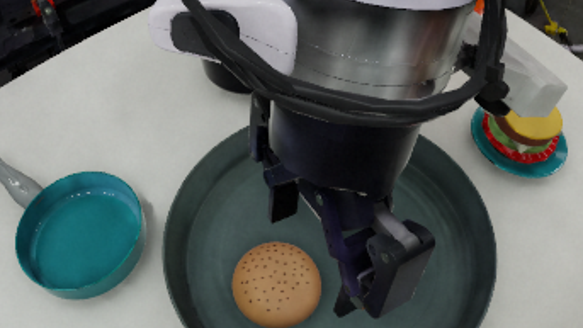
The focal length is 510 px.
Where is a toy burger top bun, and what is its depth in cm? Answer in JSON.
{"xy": [276, 267], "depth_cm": 36.3}
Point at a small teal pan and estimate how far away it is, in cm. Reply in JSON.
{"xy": [67, 242], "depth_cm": 41.0}
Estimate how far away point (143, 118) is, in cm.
48.9
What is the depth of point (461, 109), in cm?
48.5
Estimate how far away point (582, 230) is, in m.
0.41
